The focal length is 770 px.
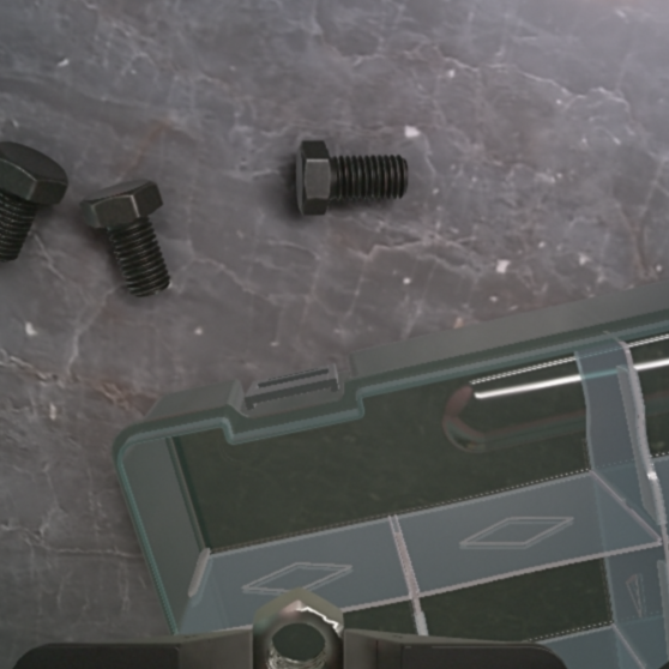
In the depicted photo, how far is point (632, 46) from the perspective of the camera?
0.249 m

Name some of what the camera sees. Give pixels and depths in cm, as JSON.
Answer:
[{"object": "black screw", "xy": [7, 224], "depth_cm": 23.6}]

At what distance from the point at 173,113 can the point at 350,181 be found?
6.1cm

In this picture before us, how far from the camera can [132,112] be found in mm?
246

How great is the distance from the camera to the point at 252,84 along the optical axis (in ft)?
0.806

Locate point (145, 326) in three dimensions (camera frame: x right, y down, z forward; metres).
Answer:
(-0.064, -0.003, 0.261)

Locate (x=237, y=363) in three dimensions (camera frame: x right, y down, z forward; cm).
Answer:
(-3.3, 1.0, 26.5)

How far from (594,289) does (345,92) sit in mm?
105

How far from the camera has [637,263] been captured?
264 millimetres

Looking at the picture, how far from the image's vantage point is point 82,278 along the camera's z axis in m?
0.257

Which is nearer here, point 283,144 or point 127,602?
point 283,144

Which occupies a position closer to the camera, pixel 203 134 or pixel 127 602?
pixel 203 134

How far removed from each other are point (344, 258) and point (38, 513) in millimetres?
143

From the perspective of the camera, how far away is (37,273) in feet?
0.839

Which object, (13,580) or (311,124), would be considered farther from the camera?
(13,580)

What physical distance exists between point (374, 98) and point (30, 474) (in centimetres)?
17.4

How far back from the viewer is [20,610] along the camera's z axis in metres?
0.283

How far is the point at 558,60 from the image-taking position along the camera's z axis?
0.815 feet
